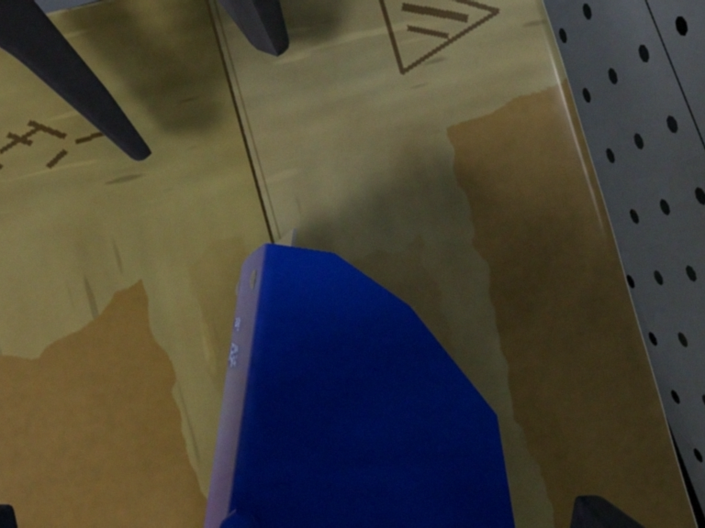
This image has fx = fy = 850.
Input: Of the spot at pixel (523, 87) and the spot at pixel (322, 302), is the latter farther from the camera? Return JSON.
Output: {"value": false}
Input: distance camera the spot at pixel (166, 413)
Answer in mm. Return JSON.
Output: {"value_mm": 179}
Input: What's the distance from my viewpoint to the spot at pixel (395, 25) (mm)? Return JSON.
Output: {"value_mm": 190}
Input: i need the depth for the spot at pixel (453, 249)
Answer in mm. Return JSON.
Output: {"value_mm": 188}
